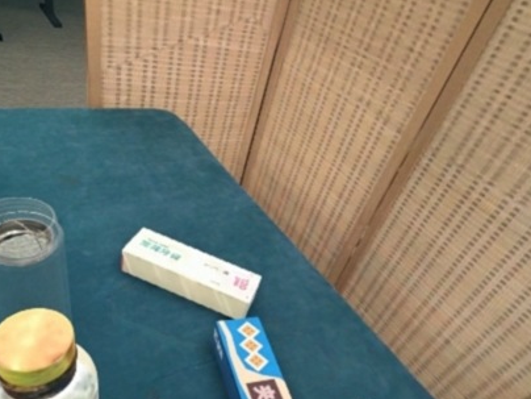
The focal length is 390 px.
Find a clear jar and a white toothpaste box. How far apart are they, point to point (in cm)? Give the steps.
Clear jar: pixel (24, 264), depth ≈ 30.5 cm
White toothpaste box: pixel (229, 299), depth ≈ 51.4 cm
Difference across the image ≈ 16.3 cm
Depth difference = 51.4 − 30.5 = 20.9 cm
Total distance = √(difference across the image² + depth difference²) = √(16.3² + 20.9²) = 26.5 cm
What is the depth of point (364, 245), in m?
0.971
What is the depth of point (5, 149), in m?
0.709
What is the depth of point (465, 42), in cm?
68.8
